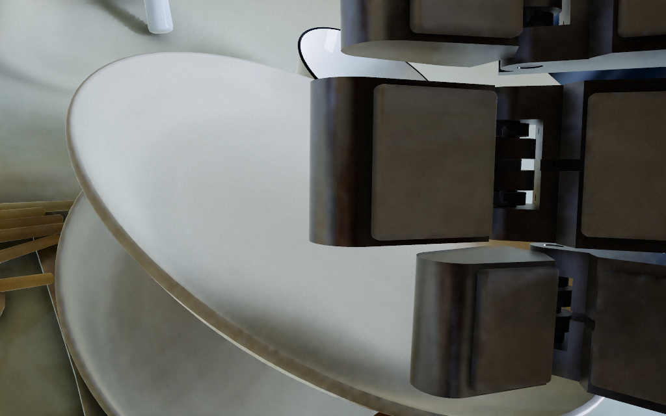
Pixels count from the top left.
camera to the spot at <640, 207> distance pls
(in centimeters) Answer: The spot at <640, 207> lies at roughly 9.4 cm from the camera.
how far away is the spot at <43, 345> from the wooden chopstick located at <45, 231>
(in centimeters) Answer: distance from the wooden chopstick located at <45, 231> to the spot at <43, 345> is roughly 4.6 cm
Need to know if the wooden chopstick located at <45, 231> is further from the camera than the spot at <417, 310>. Yes or no? Answer: Yes.
Please estimate how far the spot at <417, 310> lies from the spot at <66, 193>. (in centimeters) Answer: The distance of the spot at <417, 310> from the spot at <66, 193> is about 19.5 cm.
From the camera, how far is the spot at <66, 193>? (in centimeters) Answer: The estimated depth of the spot at <66, 193> from the camera is 24.6 cm.
